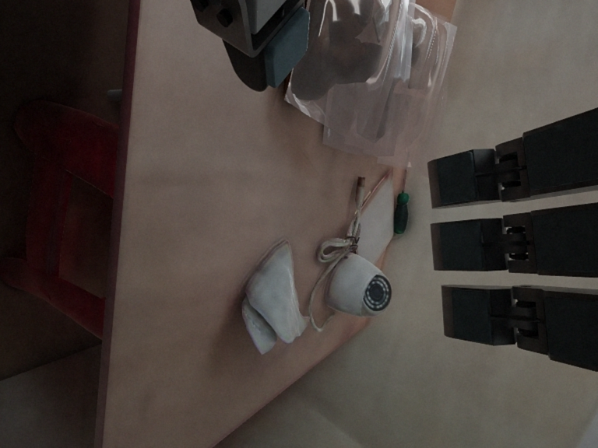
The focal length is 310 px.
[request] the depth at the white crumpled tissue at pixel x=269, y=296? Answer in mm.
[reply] 283 mm.
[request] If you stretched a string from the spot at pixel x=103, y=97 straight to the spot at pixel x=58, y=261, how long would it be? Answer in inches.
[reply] 14.9 in.
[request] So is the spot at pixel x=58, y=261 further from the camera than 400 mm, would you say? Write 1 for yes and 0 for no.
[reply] 1
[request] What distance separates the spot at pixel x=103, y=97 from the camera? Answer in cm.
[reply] 67.9 cm.
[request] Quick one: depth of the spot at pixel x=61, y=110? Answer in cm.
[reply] 55.4 cm.
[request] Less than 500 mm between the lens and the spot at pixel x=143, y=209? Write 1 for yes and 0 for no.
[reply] 1
